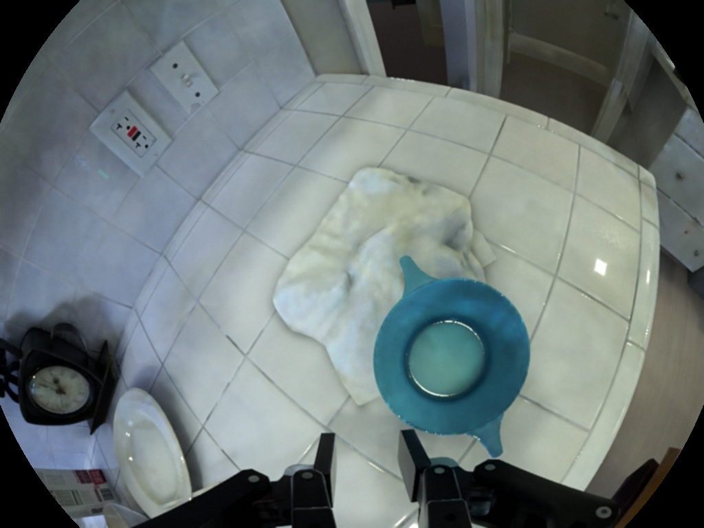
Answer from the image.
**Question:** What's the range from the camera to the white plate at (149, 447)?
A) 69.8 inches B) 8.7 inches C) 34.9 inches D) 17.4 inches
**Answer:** B

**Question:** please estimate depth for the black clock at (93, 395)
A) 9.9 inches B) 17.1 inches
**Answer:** A

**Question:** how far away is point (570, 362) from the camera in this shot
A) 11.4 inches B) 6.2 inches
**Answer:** B

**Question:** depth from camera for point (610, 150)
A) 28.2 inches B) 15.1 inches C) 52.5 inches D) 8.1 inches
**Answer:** D

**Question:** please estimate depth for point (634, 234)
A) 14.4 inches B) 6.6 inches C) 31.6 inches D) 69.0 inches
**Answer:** B

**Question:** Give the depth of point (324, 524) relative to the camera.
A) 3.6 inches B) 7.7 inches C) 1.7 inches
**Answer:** C

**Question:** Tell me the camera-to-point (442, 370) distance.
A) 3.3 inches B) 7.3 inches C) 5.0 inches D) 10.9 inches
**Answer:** B

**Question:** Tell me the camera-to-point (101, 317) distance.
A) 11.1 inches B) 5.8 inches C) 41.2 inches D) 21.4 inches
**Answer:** A

